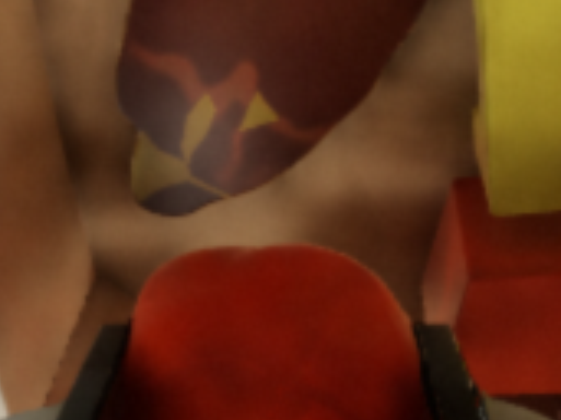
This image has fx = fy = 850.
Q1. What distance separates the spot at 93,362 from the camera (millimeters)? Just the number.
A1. 138

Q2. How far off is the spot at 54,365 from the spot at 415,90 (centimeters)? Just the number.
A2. 9.8

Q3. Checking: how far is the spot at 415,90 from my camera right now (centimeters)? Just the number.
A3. 18.1

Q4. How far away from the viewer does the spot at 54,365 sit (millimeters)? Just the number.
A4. 187

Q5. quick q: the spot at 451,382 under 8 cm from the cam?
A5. No

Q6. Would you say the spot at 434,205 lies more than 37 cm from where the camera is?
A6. No

